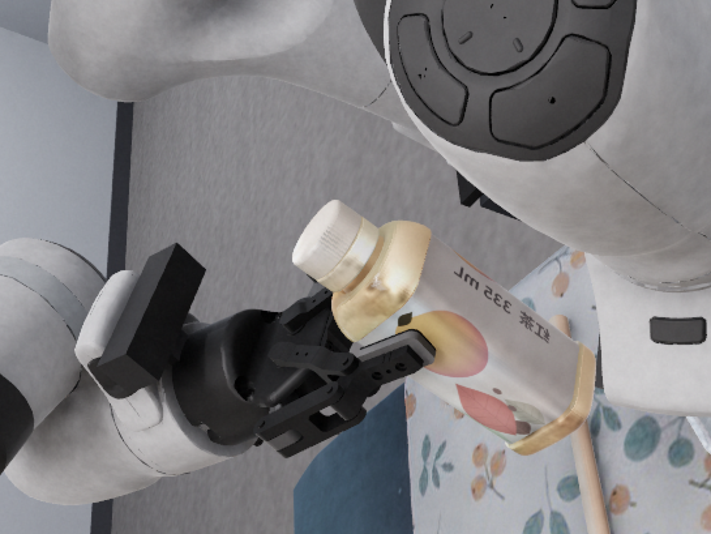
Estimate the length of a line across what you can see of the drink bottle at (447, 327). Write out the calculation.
Real span ≈ 16.0 cm
Endpoints: (345, 252), (581, 424)
Span in the image = sqrt((581 - 345)^2 + (424 - 252)^2) = 292 px
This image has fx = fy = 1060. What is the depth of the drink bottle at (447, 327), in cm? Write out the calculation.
Depth = focal length * real span / span in the image = 1060 * 16.0 / 292 = 58.1 cm
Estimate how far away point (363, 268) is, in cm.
54.5
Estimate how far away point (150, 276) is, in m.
0.624
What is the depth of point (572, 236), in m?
0.317
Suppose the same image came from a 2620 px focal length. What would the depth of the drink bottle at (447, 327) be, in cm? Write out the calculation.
Depth = focal length * real span / span in the image = 2620 * 16.0 / 292 = 143.6 cm
